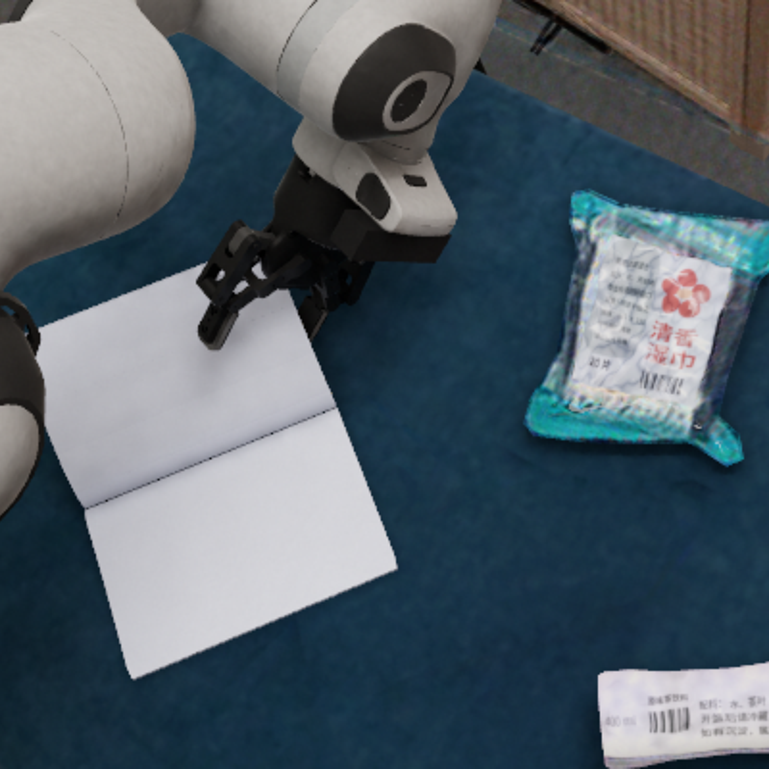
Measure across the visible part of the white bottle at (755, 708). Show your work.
Real span ≈ 5.5 cm
Endpoints: (752, 665), (759, 751)
Span in pixels = √((759 − 752)² + (751 − 665)²) = 86 px
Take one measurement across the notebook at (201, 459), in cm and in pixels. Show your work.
Real span ≈ 28.4 cm
Endpoints: (135, 290), (266, 624)
Span in pixels = √((266 − 135)² + (624 − 290)²) = 359 px
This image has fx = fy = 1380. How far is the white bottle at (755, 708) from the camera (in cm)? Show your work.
Distance = focal length × real span ÷ span in pixels = 1380 × 5.5 ÷ 86 = 88.3 cm
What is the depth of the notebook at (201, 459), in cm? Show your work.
Distance = focal length × real span ÷ span in pixels = 1380 × 28.4 ÷ 359 = 109.2 cm
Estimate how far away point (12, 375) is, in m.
0.577
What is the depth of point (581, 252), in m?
1.120
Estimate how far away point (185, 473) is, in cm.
107.9
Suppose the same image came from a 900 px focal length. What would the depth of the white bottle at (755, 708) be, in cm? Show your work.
Distance = focal length × real span ÷ span in pixels = 900 × 5.5 ÷ 86 = 57.6 cm
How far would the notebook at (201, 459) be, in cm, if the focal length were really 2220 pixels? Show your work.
Distance = focal length × real span ÷ span in pixels = 2220 × 28.4 ÷ 359 = 175.6 cm
